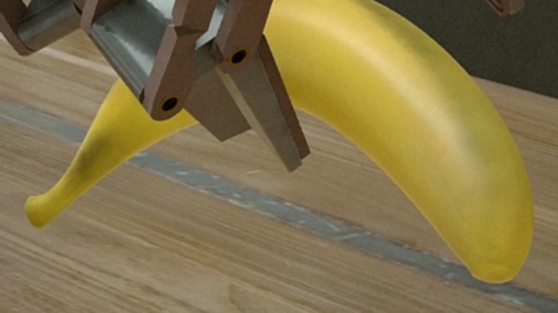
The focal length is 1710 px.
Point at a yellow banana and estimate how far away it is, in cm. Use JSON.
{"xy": [351, 51], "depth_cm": 45.4}
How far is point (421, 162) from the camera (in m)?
0.425
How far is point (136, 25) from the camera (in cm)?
37.9
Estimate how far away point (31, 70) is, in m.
1.026
